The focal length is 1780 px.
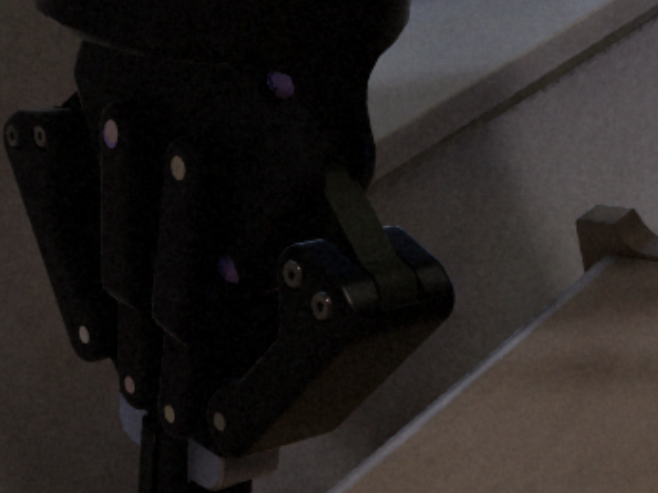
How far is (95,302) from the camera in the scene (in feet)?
1.322

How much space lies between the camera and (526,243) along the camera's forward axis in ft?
3.114

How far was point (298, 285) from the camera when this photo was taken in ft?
1.110

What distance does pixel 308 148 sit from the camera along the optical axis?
1.113 feet

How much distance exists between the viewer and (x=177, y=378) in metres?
0.379

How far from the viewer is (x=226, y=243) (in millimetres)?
360

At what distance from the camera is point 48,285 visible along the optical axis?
0.734m

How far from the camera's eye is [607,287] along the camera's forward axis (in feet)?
2.696

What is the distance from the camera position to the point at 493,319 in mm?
938

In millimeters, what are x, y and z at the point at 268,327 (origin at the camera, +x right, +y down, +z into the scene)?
(-13, 17, 383)

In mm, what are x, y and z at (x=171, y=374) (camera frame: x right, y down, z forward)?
(-33, 27, 380)

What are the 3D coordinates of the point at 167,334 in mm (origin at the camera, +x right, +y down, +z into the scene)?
(-33, 19, 378)
